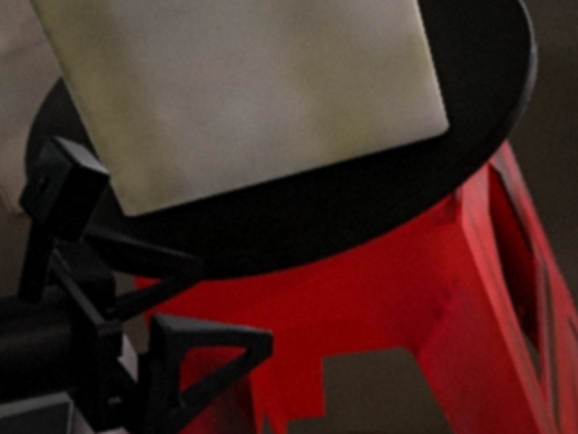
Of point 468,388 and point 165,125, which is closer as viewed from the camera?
point 165,125

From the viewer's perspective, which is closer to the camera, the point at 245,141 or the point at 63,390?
the point at 63,390

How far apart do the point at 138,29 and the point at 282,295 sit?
23.4 cm

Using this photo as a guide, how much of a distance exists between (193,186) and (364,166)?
117 millimetres

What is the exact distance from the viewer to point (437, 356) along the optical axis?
3.644ft

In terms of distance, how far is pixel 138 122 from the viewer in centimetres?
100.7

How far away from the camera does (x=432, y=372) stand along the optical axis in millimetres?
1120

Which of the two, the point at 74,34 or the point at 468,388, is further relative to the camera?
the point at 468,388

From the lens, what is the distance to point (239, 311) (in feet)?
3.63

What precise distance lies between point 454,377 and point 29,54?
988 mm

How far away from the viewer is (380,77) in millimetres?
998

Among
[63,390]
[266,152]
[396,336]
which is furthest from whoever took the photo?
[396,336]

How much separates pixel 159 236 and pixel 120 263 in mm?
32

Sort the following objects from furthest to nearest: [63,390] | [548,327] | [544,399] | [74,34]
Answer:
[548,327] → [544,399] → [74,34] → [63,390]

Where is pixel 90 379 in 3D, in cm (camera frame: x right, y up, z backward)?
(-10.3, -8.4, -80.1)

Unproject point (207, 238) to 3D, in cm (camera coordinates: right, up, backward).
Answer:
(-5.3, -1.4, -101.3)

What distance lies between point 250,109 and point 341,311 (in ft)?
0.57

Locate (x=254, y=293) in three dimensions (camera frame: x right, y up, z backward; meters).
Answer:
(-0.025, -0.054, -1.097)

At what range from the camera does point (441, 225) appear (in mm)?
1049

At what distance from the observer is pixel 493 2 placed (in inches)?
44.63

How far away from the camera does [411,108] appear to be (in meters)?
1.01

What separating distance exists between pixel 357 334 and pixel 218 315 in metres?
0.40

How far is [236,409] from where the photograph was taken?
1163mm
